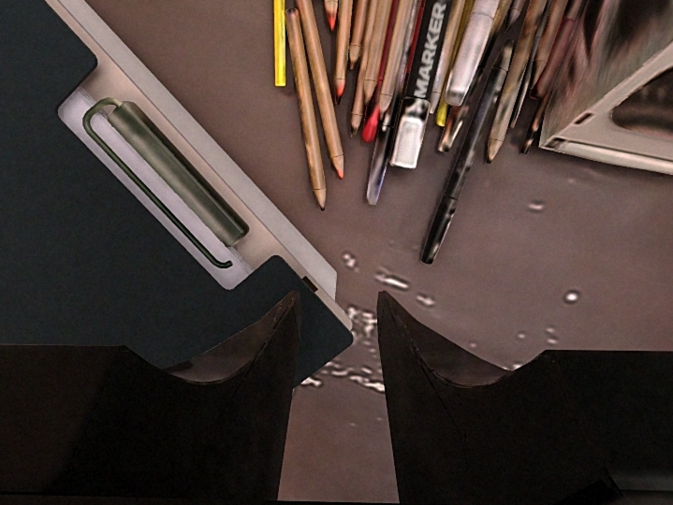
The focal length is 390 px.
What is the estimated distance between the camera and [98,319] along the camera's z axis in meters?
0.202

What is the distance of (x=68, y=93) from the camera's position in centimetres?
16.9

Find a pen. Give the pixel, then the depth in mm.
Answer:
(446, 201), 250 mm

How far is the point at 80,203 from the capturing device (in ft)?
0.604

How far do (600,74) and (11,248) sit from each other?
0.302 meters

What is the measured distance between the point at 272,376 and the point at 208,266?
11.1 cm

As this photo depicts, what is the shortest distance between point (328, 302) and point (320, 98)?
12.3 centimetres

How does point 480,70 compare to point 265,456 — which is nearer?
point 265,456

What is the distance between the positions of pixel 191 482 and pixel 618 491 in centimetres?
4.7

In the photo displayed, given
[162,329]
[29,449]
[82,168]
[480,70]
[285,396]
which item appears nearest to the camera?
[29,449]

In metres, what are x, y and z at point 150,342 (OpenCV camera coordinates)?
(-0.095, 0.045, 0.205)

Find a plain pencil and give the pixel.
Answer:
(384, 9)

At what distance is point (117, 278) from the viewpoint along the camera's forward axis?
195mm

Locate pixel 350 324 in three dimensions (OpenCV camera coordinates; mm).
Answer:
(7, 37, 216)

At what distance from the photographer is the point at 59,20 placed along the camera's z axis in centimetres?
15.9

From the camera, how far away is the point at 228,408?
6.8 cm

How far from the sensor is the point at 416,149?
9.09 inches

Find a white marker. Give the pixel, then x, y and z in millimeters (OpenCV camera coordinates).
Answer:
(472,48), at (77, -117, 214)

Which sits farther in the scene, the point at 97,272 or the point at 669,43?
the point at 97,272

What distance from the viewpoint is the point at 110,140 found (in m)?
0.181
